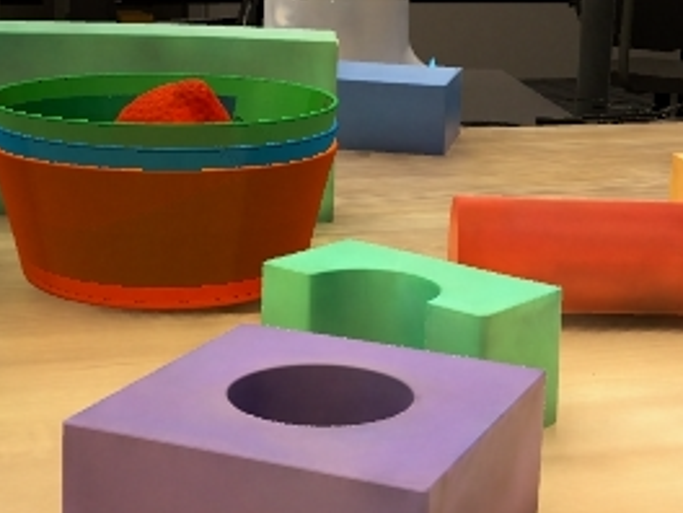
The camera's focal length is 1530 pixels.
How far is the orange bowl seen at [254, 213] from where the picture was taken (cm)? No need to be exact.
Maybe 49 centimeters.
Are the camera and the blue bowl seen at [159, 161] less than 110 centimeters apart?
yep
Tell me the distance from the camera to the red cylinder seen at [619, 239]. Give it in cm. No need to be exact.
Looks like 50 centimeters.
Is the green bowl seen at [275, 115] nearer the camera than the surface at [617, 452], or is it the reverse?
It's the surface at [617, 452].
